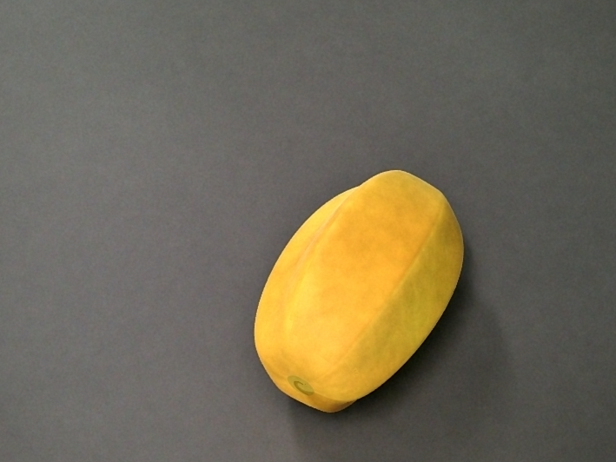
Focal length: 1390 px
(1) Could you estimate how far the spot at pixel (x=48, y=435) is from the camera?
Solution: The range from the camera to the spot at pixel (x=48, y=435) is 0.44 metres.
(2) What margin of depth does the spot at pixel (x=444, y=88) have over the yellow fruit at (x=324, y=323)?
Solution: Compared with the yellow fruit at (x=324, y=323), the spot at pixel (x=444, y=88) is farther from the lens by 0.12 metres.
(3) As seen in the photo, which lies farther from the camera: the spot at pixel (x=49, y=145) or the spot at pixel (x=110, y=438)?
Solution: Looking at the spot at pixel (x=49, y=145) and the spot at pixel (x=110, y=438), the one further back is the spot at pixel (x=49, y=145).
(4) Between the yellow fruit at (x=324, y=323) and the spot at pixel (x=49, y=145), how far is it?
Solution: The segment joining the spot at pixel (x=49, y=145) and the yellow fruit at (x=324, y=323) has a length of 0.17 metres.
(5) Depth to the spot at pixel (x=532, y=181), please.
Solution: Looking through the camera, the spot at pixel (x=532, y=181) is about 0.49 metres away.
(6) Along the viewing direction, how far away is the spot at pixel (x=499, y=413)?
Solution: The depth of the spot at pixel (x=499, y=413) is 0.43 metres.
(7) From where this photo was taken, how far away is the spot at pixel (x=180, y=399)?
Solution: From the lens, the spot at pixel (x=180, y=399) is about 0.44 metres away.
